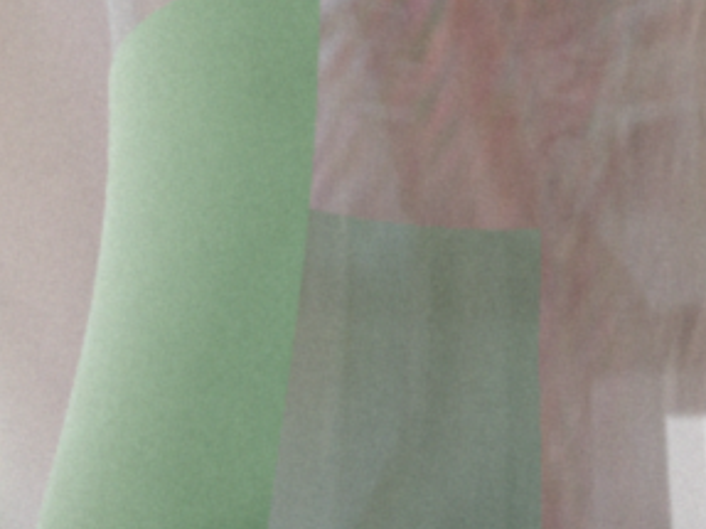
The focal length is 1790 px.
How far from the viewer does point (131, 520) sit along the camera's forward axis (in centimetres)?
9.7

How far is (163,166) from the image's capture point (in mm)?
108

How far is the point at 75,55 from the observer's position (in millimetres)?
202

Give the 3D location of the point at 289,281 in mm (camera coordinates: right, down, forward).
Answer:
(-3, 1, 97)

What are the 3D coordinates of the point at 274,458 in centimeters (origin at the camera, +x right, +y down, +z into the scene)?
(-0.4, 1.0, 9.3)

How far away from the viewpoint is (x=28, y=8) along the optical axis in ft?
0.675

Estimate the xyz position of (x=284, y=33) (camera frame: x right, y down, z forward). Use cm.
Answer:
(-0.4, -1.3, 10.3)

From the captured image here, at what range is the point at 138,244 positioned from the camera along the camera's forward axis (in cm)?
10.8

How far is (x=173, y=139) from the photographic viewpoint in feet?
0.353

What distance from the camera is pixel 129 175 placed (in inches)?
4.41

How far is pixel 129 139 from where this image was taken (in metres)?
0.113

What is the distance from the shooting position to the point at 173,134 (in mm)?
108
